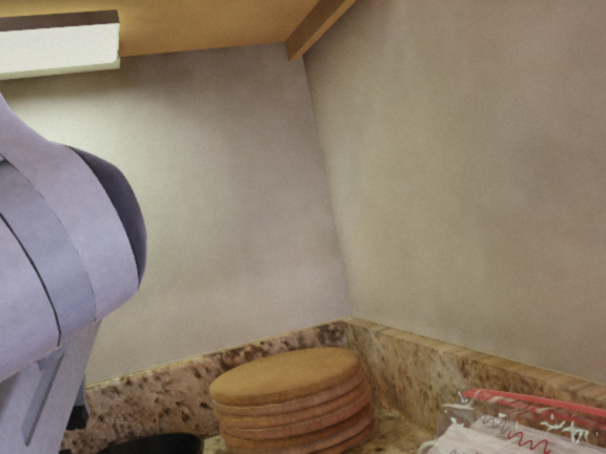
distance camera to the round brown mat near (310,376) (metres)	0.669
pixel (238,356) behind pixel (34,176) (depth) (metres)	0.521
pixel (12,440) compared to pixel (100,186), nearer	pixel (100,186)
